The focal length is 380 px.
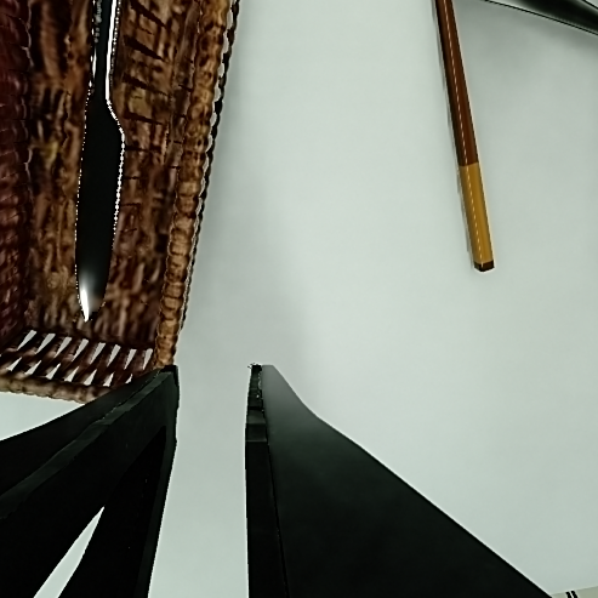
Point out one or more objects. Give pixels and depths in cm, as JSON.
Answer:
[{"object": "wooden chopstick", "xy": [477, 214], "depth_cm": 18.8}, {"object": "silver knife", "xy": [100, 198], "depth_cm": 16.3}]

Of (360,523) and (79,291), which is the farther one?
(79,291)

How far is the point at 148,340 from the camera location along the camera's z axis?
0.201m

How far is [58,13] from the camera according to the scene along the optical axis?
13.3 cm

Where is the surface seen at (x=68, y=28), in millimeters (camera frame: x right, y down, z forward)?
(-94, -110, 136)

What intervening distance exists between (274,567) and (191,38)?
6.94 inches

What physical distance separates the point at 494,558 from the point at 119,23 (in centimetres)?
18.6

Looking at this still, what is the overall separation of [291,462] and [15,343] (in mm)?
194

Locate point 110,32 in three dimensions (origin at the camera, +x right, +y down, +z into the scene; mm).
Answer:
(-75, -106, 134)

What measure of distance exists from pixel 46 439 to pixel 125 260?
150mm

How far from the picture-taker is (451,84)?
16.2 centimetres

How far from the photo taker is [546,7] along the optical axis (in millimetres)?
149

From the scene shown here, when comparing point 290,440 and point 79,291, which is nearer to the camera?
point 290,440

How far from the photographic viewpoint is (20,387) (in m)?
0.154

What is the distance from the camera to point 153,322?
19.7 centimetres

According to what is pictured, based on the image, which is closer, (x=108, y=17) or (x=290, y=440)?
(x=290, y=440)

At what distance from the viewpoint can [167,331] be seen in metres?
0.149

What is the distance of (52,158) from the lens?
156 millimetres
